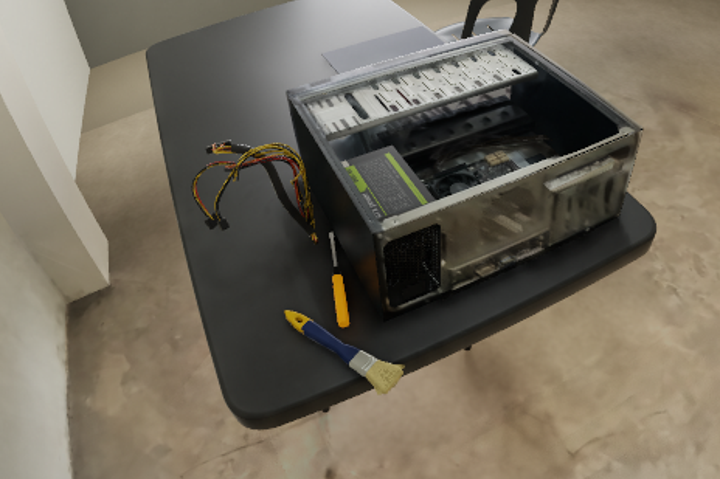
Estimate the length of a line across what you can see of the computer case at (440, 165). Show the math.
Physical size ≈ 45.7 cm
Opposite edges: (323, 210), (610, 102)
Size in the image = √((610 − 323)² + (210 − 102)²) = 307 px
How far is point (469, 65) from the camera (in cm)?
88.1
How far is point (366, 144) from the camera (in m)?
0.96
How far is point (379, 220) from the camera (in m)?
0.63
